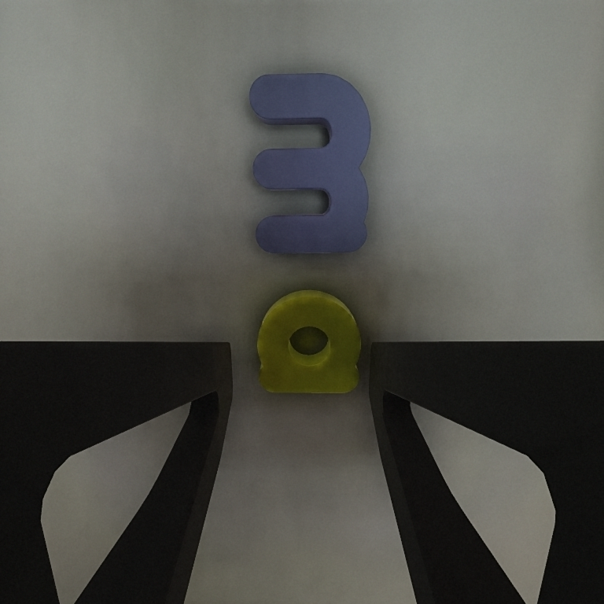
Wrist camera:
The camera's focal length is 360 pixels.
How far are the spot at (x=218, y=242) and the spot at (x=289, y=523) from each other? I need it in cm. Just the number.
8.7
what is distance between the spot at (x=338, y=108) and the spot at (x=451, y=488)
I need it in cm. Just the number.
10.7
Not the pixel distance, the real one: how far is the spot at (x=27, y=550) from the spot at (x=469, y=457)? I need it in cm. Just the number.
10.7
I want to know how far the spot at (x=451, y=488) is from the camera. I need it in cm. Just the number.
10.7
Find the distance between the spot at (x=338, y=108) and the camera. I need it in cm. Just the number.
7.3
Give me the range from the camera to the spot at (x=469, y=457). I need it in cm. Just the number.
10.4
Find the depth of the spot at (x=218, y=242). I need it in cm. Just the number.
8.8
